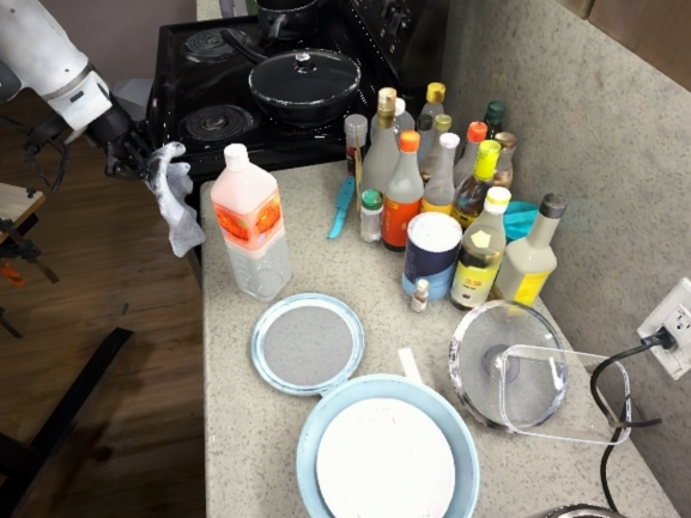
Now determine: the grey towel at x=165, y=196 or the surface at x=224, y=66, which is farther from the camera? the surface at x=224, y=66
The surface at x=224, y=66 is how far from the grey towel at x=165, y=196? A rough figure will do. 0.71 metres
please estimate depth for the sauce bottle at x=470, y=286
A rough figure will do. 0.75 metres
